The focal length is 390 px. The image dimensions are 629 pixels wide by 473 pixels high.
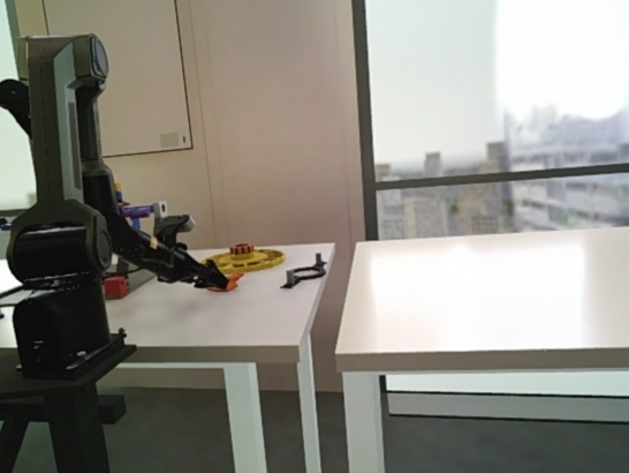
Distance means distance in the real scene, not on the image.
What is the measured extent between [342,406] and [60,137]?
4.933 feet

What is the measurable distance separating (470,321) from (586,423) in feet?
4.280

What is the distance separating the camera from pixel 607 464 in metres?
1.252

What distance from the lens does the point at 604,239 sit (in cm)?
98.2

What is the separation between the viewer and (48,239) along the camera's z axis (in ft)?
1.430

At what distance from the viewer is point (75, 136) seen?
485mm

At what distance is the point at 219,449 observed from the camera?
56.10 inches

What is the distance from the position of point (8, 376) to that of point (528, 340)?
2.026ft

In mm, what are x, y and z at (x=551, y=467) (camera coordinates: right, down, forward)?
(740, 724, 1251)

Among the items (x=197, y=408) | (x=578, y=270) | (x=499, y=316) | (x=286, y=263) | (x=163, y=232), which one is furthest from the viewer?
(x=197, y=408)

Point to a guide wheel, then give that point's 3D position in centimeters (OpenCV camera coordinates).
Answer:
(248, 253), at (-17.1, 4.3, 98.8)

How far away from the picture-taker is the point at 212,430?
153.1 centimetres

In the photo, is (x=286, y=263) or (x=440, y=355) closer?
(x=440, y=355)

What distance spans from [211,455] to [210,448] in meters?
0.039

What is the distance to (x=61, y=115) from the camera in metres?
0.459

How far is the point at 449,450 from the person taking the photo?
1351mm

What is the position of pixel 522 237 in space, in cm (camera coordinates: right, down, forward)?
(57.3, 0.2, 108.5)

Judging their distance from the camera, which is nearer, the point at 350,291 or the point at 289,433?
the point at 350,291
